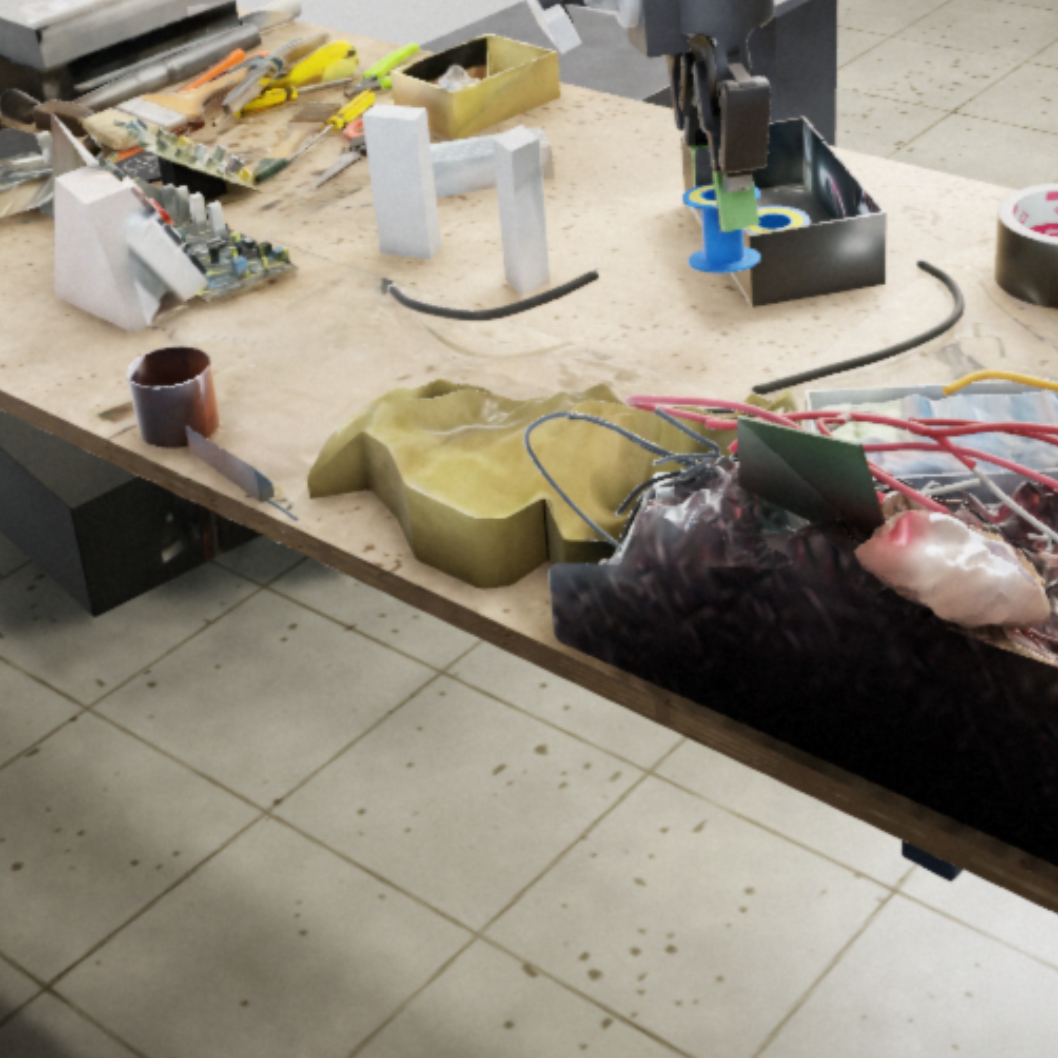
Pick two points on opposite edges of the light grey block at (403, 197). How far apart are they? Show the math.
Real span ≈ 11.3 cm
Edges: (393, 105), (410, 256)
Apparent span = sqrt((410 - 393)^2 + (256 - 105)^2) = 152 px
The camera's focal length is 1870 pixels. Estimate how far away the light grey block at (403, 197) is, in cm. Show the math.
Distance = focal length * real span / apparent span = 1870 * 11.3 / 152 = 139.0 cm
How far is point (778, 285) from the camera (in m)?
1.278
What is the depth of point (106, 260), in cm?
127.8
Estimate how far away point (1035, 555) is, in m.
0.897
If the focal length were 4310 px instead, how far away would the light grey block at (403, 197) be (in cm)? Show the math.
Distance = focal length * real span / apparent span = 4310 * 11.3 / 152 = 320.4 cm
